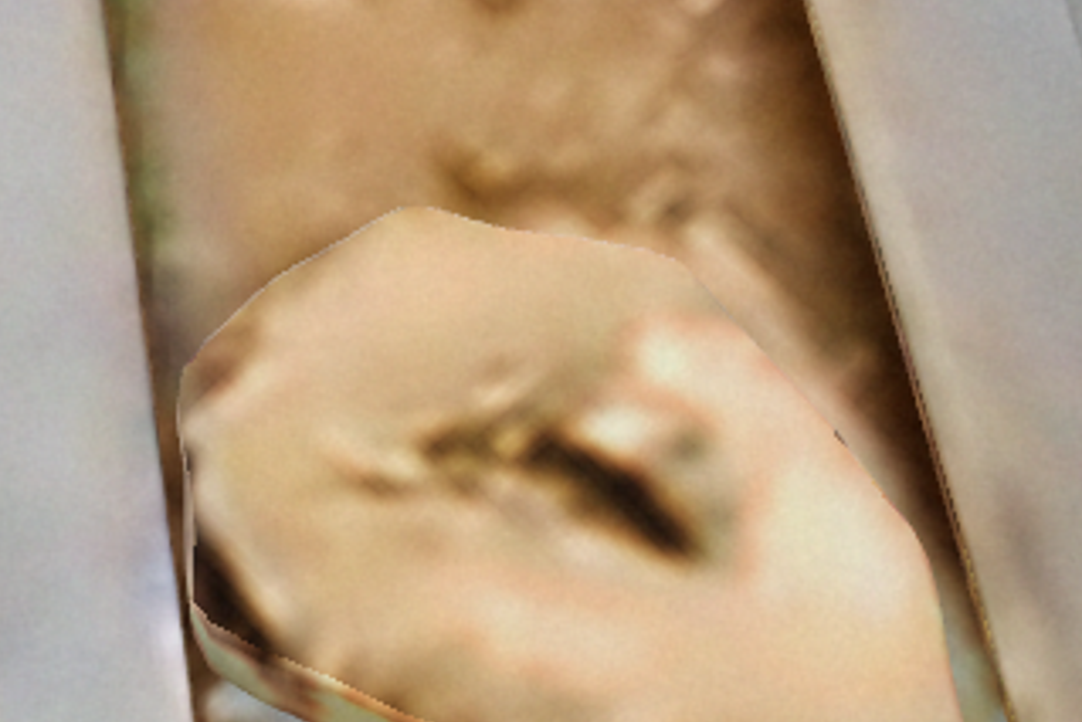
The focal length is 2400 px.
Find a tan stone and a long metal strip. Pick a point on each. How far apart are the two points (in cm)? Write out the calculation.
Tan stone: at (608, 605), depth ~ 17.2 cm
Long metal strip: at (1029, 411), depth ~ 17.2 cm
Gap in the image plane ~ 3.3 cm
Depth gap = 17.2 - 17.2 = 0.0 cm
Total distance = sqrt(gap in the image plane**2 + depth gap**2) = sqrt(3.3**2 + 0.0**2) = 3.3 cm
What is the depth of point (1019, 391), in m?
0.17
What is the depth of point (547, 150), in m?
0.20
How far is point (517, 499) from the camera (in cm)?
17.4
